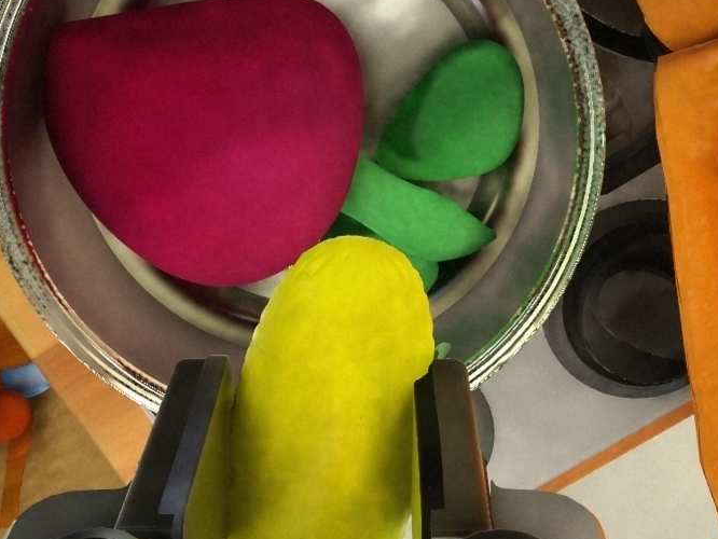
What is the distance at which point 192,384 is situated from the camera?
0.124 metres

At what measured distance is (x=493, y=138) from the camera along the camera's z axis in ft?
0.787

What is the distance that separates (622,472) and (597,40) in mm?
743

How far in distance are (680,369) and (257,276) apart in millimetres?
130

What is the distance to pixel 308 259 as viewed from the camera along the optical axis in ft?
0.408

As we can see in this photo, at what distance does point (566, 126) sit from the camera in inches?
8.31

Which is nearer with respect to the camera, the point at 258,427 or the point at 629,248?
the point at 258,427

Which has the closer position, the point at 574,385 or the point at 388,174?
the point at 388,174

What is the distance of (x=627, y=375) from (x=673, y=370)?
0.013m

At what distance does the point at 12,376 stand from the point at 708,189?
0.941ft

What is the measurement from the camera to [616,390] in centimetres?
29.0

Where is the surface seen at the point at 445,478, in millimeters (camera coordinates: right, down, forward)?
(9, 23, 105)

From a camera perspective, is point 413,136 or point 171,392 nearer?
point 171,392

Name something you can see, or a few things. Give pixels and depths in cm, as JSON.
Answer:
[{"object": "pink toy", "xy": [276, 82], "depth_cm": 21.8}]

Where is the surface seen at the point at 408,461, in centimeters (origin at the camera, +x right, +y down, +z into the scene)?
(0.6, 2.5, 12.7)

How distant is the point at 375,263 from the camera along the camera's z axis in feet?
0.398

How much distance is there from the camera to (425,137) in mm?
239

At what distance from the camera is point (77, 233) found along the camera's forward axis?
0.234m
